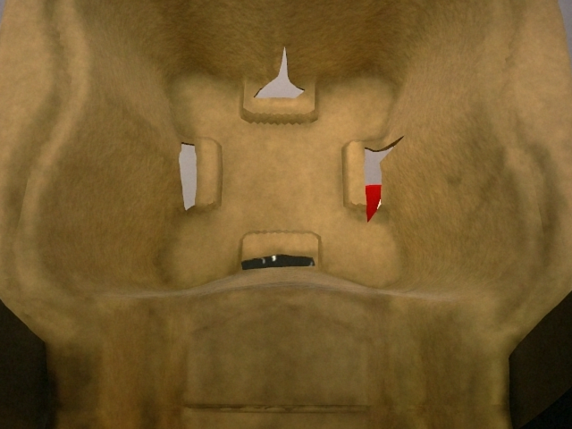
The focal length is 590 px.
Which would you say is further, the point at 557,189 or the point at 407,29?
the point at 407,29

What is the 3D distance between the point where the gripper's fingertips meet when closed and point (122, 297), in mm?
29

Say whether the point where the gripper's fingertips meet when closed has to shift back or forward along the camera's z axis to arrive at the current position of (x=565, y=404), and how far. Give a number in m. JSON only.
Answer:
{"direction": "back", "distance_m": 0.084}

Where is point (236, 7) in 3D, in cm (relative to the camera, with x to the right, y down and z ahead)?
(-1.1, -4.7, 13.5)

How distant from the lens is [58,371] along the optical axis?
0.089 m

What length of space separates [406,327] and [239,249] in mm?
49

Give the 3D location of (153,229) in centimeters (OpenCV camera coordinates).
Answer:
(-3.0, 0.3, 13.3)

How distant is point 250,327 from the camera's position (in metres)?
0.092

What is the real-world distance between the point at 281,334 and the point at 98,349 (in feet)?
0.092

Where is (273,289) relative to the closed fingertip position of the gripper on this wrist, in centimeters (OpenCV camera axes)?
(-0.1, -1.1, -0.3)

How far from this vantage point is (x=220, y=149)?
0.146m

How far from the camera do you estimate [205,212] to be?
5.55 inches

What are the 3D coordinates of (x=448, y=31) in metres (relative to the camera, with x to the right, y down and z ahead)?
(0.035, -0.039, 0.128)

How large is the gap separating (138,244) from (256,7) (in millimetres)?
59

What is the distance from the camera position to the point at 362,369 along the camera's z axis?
0.092m

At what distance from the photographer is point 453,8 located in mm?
127

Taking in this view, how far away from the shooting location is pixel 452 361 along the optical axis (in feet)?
0.303

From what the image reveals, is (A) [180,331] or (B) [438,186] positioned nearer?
(A) [180,331]

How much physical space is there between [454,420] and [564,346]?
2.3cm

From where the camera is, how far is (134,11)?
0.433 ft

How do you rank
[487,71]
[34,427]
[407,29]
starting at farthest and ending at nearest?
[407,29] > [487,71] > [34,427]

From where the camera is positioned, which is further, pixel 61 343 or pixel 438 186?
pixel 438 186

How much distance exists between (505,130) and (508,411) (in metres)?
0.048

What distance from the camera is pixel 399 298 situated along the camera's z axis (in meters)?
0.106

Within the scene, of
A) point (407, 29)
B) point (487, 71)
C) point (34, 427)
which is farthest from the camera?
point (407, 29)

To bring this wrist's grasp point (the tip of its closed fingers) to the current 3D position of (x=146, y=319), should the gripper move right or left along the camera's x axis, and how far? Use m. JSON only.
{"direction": "left", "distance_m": 0.023}

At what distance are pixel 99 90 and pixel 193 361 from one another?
5.3cm
